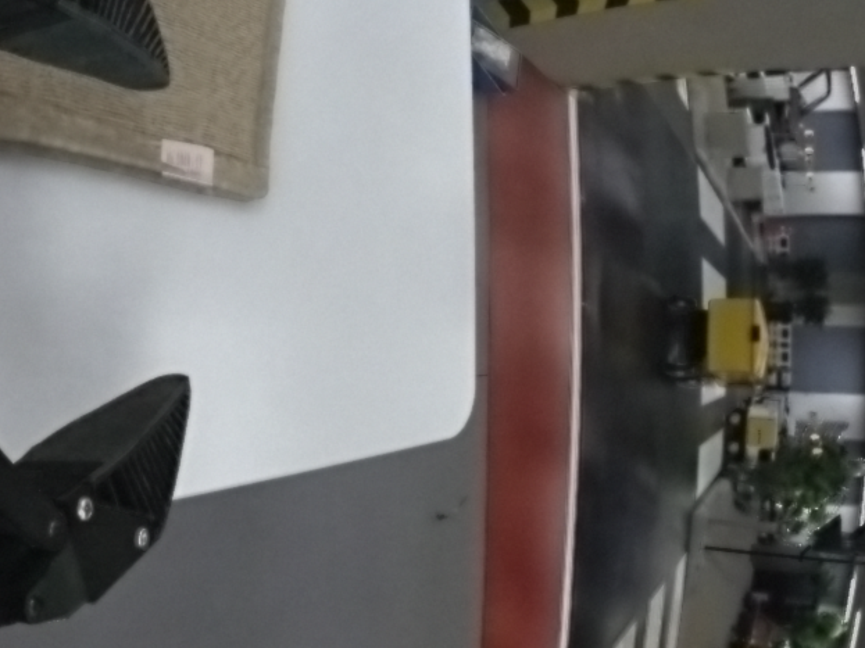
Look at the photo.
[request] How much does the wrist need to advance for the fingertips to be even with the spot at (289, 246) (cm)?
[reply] 13cm
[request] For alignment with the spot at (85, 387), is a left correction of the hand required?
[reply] yep
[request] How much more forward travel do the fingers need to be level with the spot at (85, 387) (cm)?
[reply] 2cm
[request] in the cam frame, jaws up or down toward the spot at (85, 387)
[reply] down
